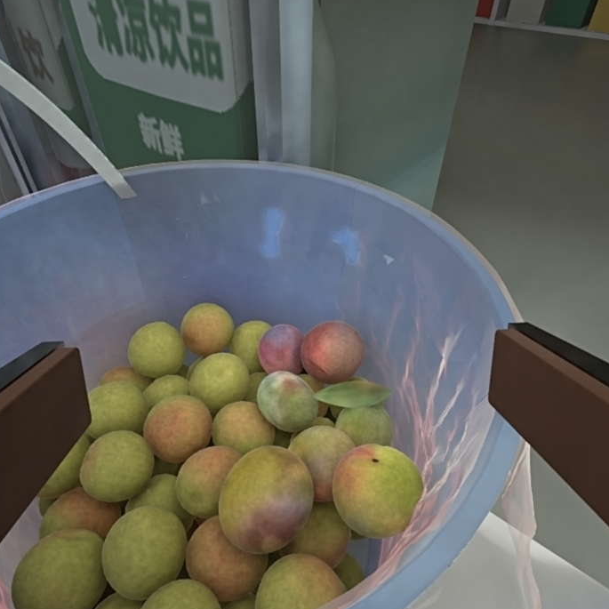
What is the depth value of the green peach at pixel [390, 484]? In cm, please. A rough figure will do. 23 centimetres
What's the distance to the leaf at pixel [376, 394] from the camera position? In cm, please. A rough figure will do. 31 centimetres
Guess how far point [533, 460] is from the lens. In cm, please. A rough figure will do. 55 centimetres
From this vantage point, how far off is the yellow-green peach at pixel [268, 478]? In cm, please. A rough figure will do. 23 centimetres
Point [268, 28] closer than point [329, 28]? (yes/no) Yes
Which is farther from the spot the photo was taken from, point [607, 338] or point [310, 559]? Point [607, 338]
